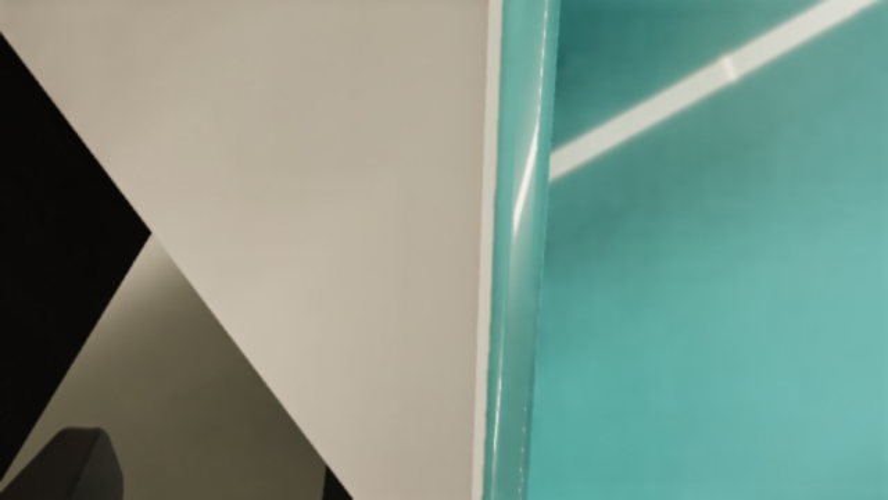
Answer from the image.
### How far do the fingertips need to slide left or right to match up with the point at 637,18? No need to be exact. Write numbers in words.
Right two centimetres

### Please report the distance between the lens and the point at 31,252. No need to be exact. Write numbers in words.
Thirty-seven centimetres

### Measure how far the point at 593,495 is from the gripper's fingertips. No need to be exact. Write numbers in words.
Ten centimetres

